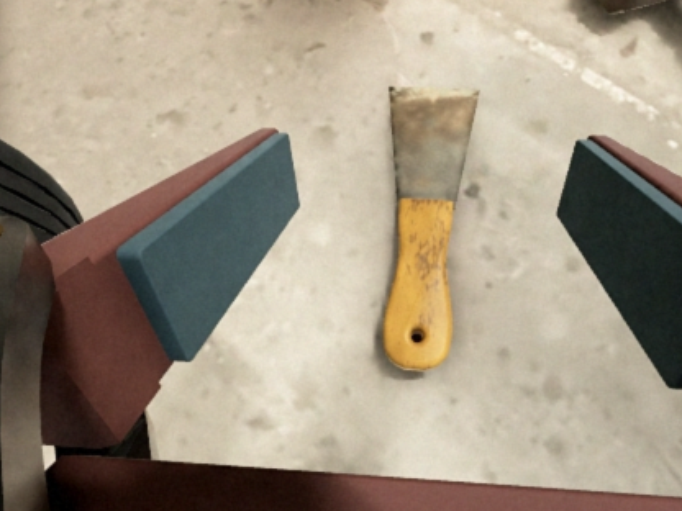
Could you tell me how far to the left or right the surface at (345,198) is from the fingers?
Left 2.0 inches.

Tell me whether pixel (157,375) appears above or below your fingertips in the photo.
Below.

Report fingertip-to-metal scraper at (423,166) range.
Approximately 5.3 inches.

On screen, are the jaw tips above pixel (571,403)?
Yes.

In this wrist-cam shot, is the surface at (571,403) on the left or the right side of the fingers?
Right.

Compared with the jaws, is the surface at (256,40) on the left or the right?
Left.

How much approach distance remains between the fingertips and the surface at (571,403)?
Approximately 1.1 inches.

